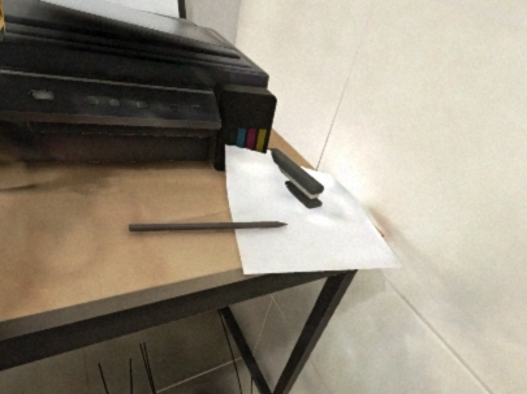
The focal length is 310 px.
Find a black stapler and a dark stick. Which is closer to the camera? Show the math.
Black stapler: pixel (306, 191), depth ~ 44.5 cm
Dark stick: pixel (275, 223), depth ~ 38.6 cm
Depths: 38.6 < 44.5
Closer to the camera: dark stick
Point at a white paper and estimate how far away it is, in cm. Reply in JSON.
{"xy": [315, 236], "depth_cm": 40.3}
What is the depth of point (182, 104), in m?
0.377
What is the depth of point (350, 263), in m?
0.379
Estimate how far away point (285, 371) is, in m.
0.768
